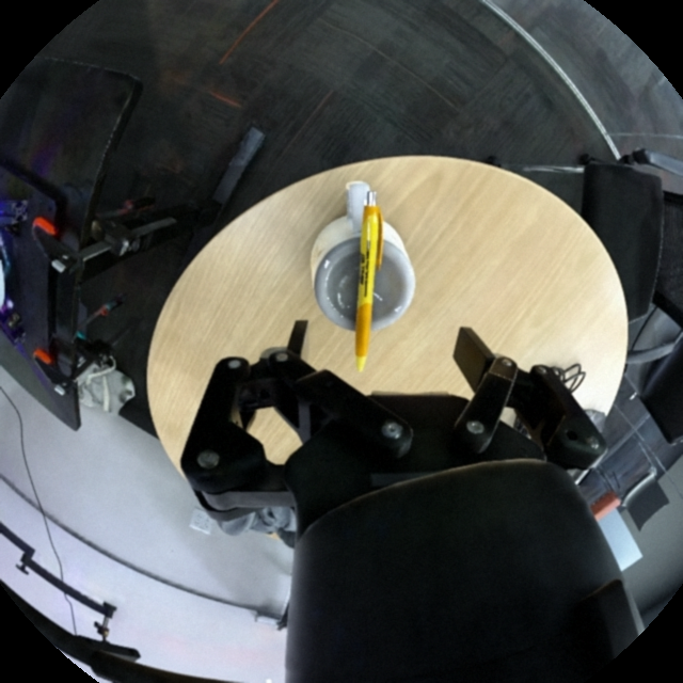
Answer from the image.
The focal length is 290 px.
The estimated depth of the yellow pen seen at <370, 218> from the camera is 17 centimeters.
The point at <130, 179> sits 81 centimeters from the camera.
Measured from the camera, the point at <377, 383> is 36 centimeters away.
The depth at the point at <185, 432> is 41 centimeters.
The distance between the lens and the point at <437, 636> is 2 centimeters.
Between the point at <437, 636> and the yellow pen seen at <370, 218>, the distance is 19 centimeters.
The depth of the point at <172, 296> is 30 centimeters.
